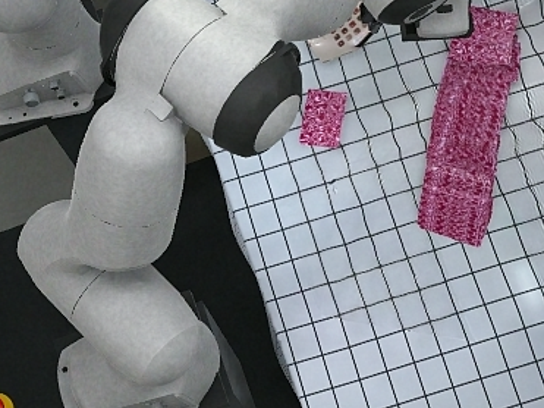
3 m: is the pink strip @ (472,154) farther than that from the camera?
no
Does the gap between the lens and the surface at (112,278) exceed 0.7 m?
yes
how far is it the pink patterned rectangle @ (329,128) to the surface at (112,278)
0.56 m
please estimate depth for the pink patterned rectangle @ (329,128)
1.90 m
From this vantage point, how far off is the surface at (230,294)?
2.42 m
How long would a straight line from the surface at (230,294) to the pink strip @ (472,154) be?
0.71 m
